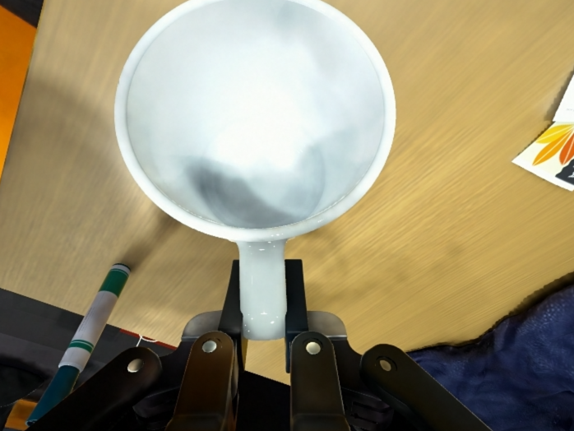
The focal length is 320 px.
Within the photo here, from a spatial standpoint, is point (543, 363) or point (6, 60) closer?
point (543, 363)

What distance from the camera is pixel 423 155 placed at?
0.234 m

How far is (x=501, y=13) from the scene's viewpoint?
0.179m

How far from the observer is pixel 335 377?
8.0 cm

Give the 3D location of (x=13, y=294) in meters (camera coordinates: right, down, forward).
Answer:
(-1.278, 0.370, 1.445)

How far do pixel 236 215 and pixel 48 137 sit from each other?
0.500ft

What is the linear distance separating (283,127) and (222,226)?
110 mm

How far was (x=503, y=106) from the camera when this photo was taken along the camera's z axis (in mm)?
213

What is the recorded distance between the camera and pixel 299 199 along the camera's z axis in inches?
7.27

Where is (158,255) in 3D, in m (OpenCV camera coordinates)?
(-0.120, 0.037, 0.291)

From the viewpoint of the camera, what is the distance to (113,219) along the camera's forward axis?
26.3 centimetres

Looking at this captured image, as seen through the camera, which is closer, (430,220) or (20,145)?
(20,145)

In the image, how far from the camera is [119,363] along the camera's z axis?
82 millimetres

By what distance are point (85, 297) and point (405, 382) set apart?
34.9 cm

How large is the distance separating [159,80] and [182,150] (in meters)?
0.037

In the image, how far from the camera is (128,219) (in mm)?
263

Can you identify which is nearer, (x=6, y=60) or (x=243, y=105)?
(x=243, y=105)
